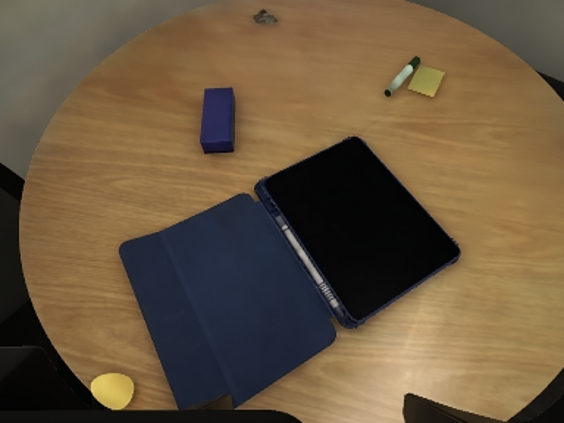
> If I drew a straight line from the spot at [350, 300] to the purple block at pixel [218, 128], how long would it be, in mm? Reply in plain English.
338 millimetres
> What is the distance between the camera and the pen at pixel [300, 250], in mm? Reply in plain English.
Approximately 476 millimetres.
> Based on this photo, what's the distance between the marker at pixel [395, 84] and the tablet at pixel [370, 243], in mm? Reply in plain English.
Somewhere around 324 millimetres.
